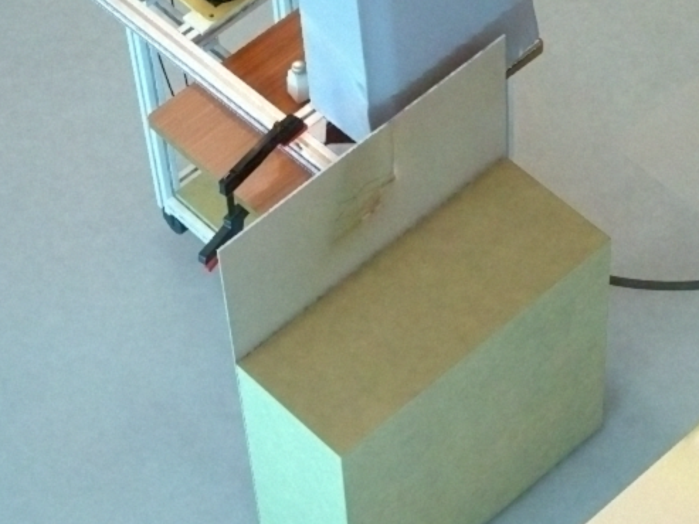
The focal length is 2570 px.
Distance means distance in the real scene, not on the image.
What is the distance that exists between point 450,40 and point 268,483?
2.832ft

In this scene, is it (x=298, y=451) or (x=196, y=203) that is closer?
(x=298, y=451)

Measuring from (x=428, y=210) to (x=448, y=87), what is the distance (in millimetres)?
285

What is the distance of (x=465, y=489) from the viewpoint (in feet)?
14.973

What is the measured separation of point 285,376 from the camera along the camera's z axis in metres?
4.234

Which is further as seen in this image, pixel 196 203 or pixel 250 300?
pixel 196 203

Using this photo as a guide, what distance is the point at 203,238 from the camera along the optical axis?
503.2 cm

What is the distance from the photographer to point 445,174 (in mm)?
4384

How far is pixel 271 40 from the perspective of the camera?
4477 mm

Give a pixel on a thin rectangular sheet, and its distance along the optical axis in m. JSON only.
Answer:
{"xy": [420, 173], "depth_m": 4.318}

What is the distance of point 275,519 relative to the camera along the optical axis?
4582 mm

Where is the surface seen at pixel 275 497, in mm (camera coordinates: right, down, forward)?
(-130, 415, 4510)

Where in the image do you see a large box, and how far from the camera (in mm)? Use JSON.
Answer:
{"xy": [431, 349], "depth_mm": 4251}

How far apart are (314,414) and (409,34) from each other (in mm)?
637

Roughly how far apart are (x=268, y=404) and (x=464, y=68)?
64.1 centimetres

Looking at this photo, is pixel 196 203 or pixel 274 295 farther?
pixel 196 203

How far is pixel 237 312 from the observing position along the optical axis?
13.660 ft

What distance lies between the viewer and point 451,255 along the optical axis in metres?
4.364

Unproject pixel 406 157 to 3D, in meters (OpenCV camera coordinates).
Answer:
(0.094, -0.173, 4.253)
